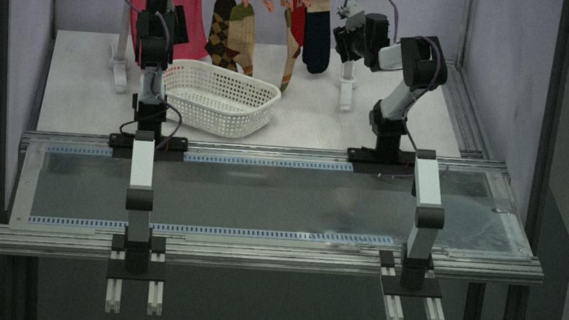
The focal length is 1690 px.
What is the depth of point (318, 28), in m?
4.721
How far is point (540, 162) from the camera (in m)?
4.071
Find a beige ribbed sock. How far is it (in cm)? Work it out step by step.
Pixel: (238, 35)
Opposite edges: (227, 38), (254, 40)
Apparent size = √((254 - 227)² + (40 - 38)²) = 27 px
Actual size ≈ 7.5 cm
Depth = focal length · actual size / apparent size = 1690 · 7.5 / 27 = 469.4 cm
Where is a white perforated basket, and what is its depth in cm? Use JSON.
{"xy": [217, 121], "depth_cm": 436.0}
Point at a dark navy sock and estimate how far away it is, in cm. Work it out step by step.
Pixel: (314, 14)
Opposite edges: (307, 36), (330, 36)
Apparent size = 330 - 307 = 23 px
Actual size ≈ 6.8 cm
Depth = focal length · actual size / apparent size = 1690 · 6.8 / 23 = 499.7 cm
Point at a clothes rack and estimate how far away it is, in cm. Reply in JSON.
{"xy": [120, 78], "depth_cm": 463.4}
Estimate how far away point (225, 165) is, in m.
4.233
